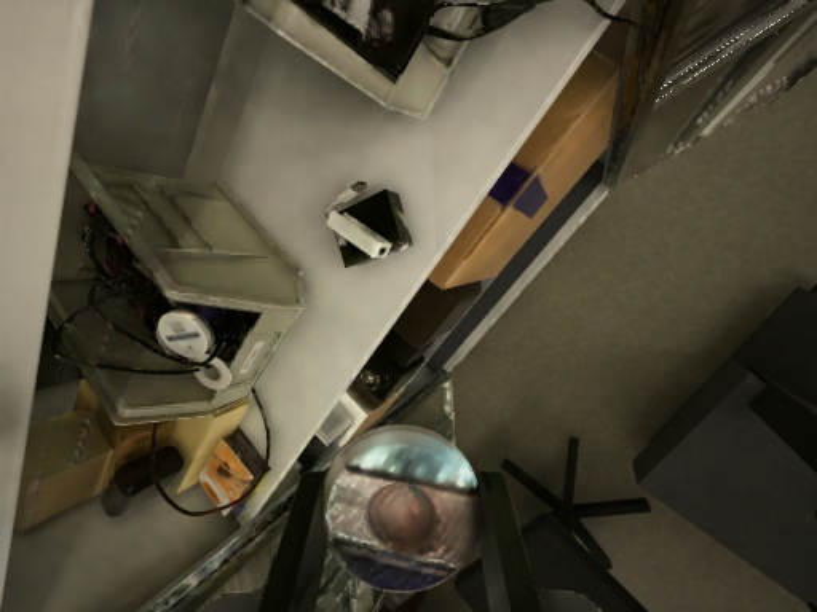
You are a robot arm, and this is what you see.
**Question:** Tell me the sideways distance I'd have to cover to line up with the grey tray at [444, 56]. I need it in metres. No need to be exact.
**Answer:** right 0.03 m

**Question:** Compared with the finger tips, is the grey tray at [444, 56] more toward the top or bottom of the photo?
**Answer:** top

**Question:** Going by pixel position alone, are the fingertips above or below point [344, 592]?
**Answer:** above

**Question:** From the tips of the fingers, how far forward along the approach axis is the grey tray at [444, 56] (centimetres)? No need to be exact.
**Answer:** about 28 cm

